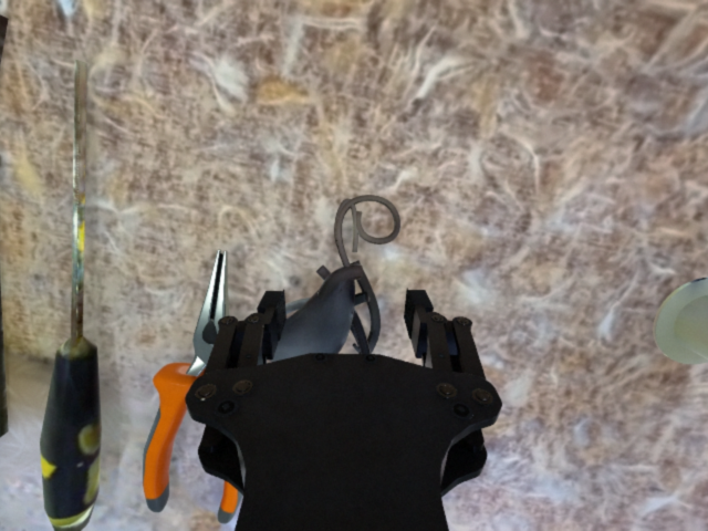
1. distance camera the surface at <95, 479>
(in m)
Approx. 0.205 m
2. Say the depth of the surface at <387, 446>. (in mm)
Approx. 83 mm
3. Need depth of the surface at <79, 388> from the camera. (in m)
Approx. 0.182 m
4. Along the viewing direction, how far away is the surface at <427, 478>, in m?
Approx. 0.076 m
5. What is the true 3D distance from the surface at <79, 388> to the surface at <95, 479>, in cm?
Approx. 6.9 cm
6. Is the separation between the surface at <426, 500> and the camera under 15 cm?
Yes
